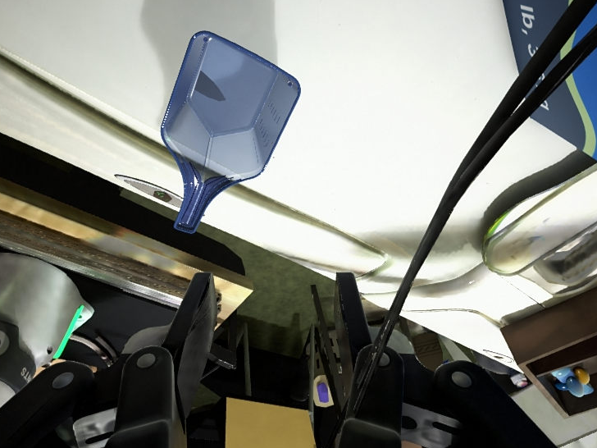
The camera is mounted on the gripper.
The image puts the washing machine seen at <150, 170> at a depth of thirty-one centimetres.
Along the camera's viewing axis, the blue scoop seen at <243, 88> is twenty-five centimetres out.
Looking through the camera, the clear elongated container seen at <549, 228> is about thirty-six centimetres away.
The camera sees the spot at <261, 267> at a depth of one hundred seventy centimetres.
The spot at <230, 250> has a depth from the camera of seventy-one centimetres.
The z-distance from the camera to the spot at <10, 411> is seven centimetres.
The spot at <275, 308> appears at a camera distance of one hundred ninety-one centimetres.
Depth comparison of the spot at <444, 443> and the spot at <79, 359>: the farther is the spot at <79, 359>.
